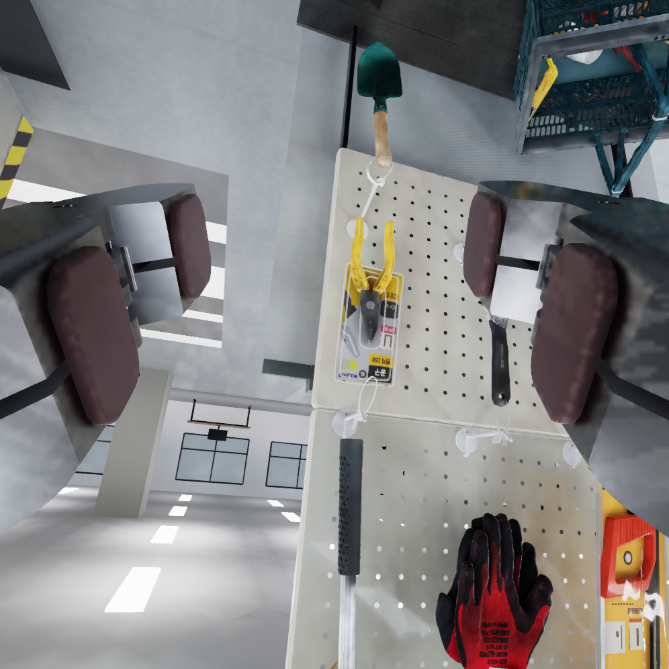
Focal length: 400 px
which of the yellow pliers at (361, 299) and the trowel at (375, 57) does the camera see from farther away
The trowel is deeper.
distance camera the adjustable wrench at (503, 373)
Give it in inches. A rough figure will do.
I'd say 19 in.
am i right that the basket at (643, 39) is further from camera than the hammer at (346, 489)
yes
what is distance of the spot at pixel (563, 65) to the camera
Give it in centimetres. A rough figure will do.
Somewhere near 73 cm.
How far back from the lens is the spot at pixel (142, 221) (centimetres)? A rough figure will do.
About 11 cm from the camera.
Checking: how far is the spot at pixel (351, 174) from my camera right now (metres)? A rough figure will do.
0.61 m.
